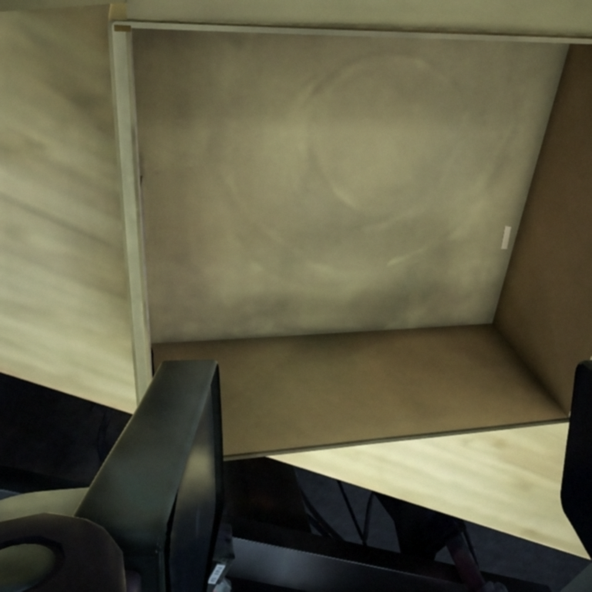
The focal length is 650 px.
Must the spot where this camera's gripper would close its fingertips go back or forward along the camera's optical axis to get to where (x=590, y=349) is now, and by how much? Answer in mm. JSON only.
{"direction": "forward", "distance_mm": 160}

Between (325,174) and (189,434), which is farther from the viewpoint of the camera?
(325,174)

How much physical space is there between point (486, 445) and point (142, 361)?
238 millimetres

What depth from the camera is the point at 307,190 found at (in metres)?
0.260

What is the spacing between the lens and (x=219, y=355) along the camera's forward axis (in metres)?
0.281

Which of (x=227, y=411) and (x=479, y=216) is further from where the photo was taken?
(x=479, y=216)

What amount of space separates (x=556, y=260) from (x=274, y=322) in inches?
4.80

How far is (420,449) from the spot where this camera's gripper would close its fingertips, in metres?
0.287

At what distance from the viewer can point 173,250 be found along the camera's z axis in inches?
10.34

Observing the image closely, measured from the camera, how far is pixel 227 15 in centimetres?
15.8

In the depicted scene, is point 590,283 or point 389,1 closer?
point 389,1

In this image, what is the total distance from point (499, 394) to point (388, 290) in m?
0.066

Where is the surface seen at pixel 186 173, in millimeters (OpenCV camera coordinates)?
(-41, -46, 246)

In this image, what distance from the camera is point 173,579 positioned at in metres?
0.049

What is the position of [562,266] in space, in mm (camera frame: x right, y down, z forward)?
(107, -12, 262)

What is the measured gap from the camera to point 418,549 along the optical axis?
2.156 feet

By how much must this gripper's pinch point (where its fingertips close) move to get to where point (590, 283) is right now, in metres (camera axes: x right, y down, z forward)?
(0.098, -0.023, 0.157)

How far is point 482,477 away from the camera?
38.6 centimetres

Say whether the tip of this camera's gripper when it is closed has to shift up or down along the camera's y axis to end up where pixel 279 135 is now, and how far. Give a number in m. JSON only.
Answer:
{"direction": "up", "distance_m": 0.078}

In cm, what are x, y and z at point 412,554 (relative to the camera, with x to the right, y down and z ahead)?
(11.8, 26.2, 65.9)

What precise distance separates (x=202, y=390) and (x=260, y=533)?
490 millimetres

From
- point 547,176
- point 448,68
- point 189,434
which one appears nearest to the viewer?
point 189,434

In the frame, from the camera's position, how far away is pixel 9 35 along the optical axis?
21.2cm

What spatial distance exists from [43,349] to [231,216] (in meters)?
0.100

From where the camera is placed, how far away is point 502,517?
1.350 ft

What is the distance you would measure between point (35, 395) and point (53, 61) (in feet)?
3.866

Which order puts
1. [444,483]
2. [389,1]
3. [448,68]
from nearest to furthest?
[389,1], [448,68], [444,483]
